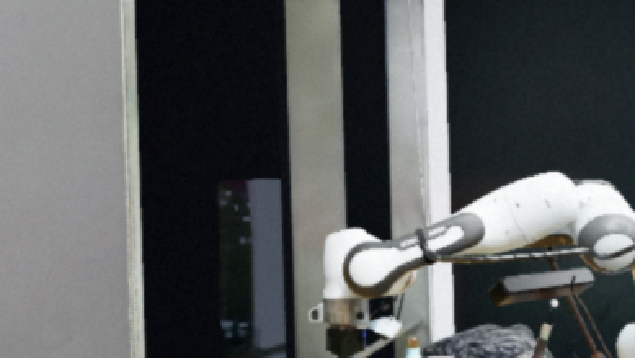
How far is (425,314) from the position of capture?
10.104 feet

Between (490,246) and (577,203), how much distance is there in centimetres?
16.2

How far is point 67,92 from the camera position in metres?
1.119

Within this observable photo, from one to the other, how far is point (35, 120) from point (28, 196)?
0.114 m

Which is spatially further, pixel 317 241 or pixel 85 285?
pixel 317 241

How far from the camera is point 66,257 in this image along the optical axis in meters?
1.099

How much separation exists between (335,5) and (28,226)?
140.4 cm

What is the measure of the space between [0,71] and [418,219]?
90.61 inches

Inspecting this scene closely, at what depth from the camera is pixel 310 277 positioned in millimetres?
2193

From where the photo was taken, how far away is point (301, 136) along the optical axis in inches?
87.14

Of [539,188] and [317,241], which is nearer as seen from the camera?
[539,188]

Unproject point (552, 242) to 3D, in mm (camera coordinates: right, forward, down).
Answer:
(538, 1579, 146)

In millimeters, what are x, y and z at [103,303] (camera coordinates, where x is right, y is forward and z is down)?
(-352, 1171, 206)

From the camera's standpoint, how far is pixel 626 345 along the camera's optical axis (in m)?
1.324

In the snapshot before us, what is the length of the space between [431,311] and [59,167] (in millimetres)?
2240

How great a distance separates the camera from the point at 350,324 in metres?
1.310

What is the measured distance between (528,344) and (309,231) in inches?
43.64

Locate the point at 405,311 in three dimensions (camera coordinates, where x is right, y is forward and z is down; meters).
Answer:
(0.398, 3.116, 0.594)

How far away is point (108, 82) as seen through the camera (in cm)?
120.6

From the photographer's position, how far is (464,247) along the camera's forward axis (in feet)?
3.856
